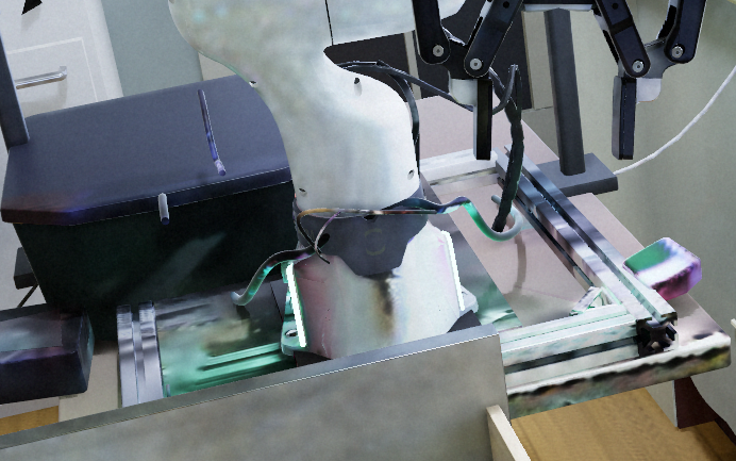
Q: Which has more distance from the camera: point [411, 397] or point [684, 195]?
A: point [684, 195]
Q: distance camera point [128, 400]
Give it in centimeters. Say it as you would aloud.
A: one hundred twenty-five centimetres
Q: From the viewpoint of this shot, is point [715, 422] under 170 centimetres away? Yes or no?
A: no
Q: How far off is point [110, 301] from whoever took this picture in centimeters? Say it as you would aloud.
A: one hundred forty-three centimetres
